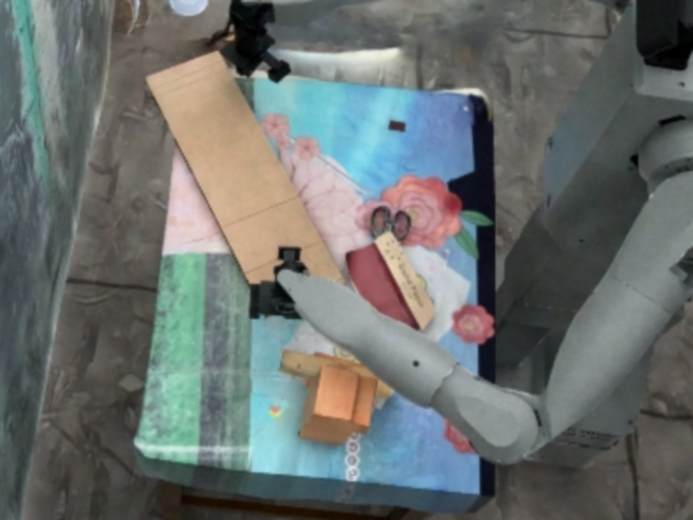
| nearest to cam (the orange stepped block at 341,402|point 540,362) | The orange stepped block at 341,402 |
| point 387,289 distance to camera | 202 centimeters |
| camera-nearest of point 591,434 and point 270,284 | Point 270,284 |
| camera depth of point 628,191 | 176 centimeters |
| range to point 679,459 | 281 centimeters |
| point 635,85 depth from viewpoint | 153 centimeters |
